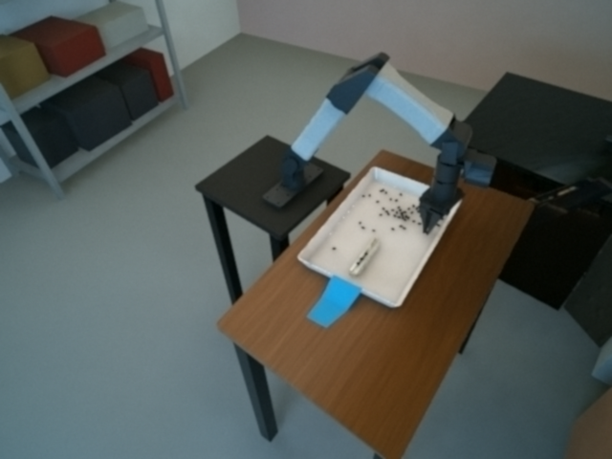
Looking at this photo, what's the depth of point (x=422, y=114)?
a: 49.1 cm b: 91.5 cm
b: 91.5 cm
Quick one: depth of the blue strip at pixel (x=335, y=308)?
a: 576.1 cm b: 98.3 cm c: 319.5 cm d: 177.2 cm
b: 98.3 cm
What's the distance to point (x=506, y=371) from the camera position?
a: 26.2 cm b: 163.7 cm c: 48.3 cm d: 88.9 cm
b: 163.7 cm
Now determine: point (x=400, y=406) or the white tray at pixel (x=382, y=276), which is farther from the camera?
a: point (x=400, y=406) b: the white tray at pixel (x=382, y=276)
b: the white tray at pixel (x=382, y=276)
Find the distance between the silver grey aluminium bar at pixel (x=370, y=246) and the camera.
a: 108.2 cm b: 61.3 cm
a: 108.2 cm
For my depth test, please say which of point (x=579, y=106) and point (x=440, y=198) is the farther object.
a: point (x=440, y=198) b: point (x=579, y=106)
b: point (x=579, y=106)
